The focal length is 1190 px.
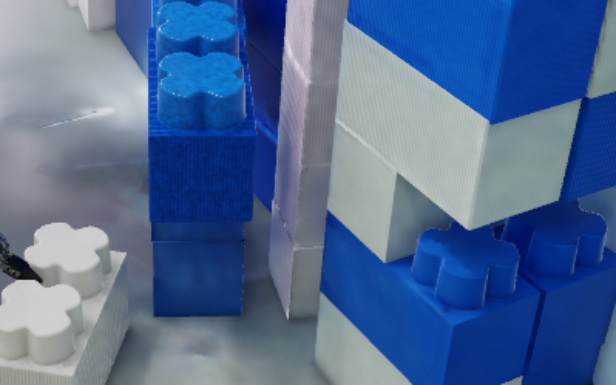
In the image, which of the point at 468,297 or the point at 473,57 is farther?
the point at 468,297

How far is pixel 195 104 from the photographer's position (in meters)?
1.617

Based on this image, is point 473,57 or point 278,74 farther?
point 278,74

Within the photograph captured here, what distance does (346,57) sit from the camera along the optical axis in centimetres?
160.9

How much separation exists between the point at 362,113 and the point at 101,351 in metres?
0.553

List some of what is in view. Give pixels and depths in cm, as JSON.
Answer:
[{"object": "blue block", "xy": [215, 180], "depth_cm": 167.2}, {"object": "white block", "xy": [48, 351], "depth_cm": 164.8}]

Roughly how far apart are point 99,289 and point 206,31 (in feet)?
1.384

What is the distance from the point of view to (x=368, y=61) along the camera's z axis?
1567 mm

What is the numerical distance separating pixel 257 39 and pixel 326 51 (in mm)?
433

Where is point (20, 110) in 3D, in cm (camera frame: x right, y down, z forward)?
(-61.6, -17.6, 253.4)

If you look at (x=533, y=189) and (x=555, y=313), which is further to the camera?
(x=555, y=313)

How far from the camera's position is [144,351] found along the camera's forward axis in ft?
6.315

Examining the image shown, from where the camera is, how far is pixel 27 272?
5.710 ft

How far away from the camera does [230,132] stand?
5.371 ft

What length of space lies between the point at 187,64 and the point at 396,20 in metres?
0.327

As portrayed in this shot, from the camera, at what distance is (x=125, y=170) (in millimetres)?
2366

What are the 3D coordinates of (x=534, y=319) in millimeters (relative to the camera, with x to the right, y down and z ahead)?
(312, 175, 1667)

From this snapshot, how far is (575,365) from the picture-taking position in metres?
1.777
